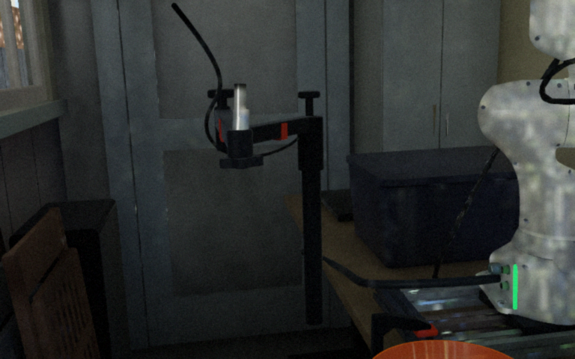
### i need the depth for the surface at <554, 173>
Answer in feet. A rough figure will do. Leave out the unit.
3

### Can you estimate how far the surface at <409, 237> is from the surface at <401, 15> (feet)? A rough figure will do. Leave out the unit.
3

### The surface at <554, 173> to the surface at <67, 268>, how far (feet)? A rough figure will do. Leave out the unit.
4

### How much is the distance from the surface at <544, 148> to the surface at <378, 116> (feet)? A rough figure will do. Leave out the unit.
4

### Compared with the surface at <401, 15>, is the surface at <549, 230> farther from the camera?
nope

